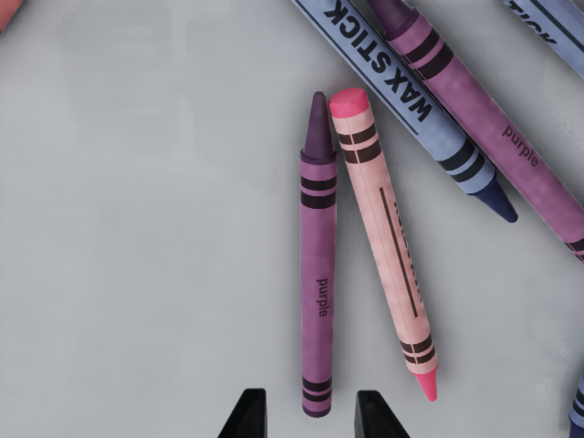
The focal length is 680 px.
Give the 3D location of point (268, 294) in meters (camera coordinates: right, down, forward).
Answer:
(-0.006, 0.019, 0.173)

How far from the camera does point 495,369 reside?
18.7 centimetres

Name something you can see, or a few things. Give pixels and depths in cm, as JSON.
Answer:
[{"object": "purple crayon", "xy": [316, 245], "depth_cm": 15.4}, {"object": "pink crayon", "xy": [414, 338], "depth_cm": 16.9}]

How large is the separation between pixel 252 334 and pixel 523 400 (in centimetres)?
8.0

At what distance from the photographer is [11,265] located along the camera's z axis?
16.8 centimetres

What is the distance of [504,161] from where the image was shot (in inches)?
5.64

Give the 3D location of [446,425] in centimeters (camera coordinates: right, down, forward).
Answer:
(4.5, 6.1, 19.9)

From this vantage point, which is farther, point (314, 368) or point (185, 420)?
point (185, 420)

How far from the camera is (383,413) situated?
12.1 centimetres

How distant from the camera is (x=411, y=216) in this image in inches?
6.30

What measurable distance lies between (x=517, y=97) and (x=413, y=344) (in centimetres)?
6.6

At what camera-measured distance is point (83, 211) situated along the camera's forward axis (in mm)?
159

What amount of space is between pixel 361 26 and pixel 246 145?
1.47 inches

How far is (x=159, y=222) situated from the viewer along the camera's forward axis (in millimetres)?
161

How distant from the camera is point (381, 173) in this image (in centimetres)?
14.5

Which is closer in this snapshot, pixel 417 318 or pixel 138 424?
pixel 417 318

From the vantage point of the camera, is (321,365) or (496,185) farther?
(321,365)

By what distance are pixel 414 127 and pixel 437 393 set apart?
0.088 m
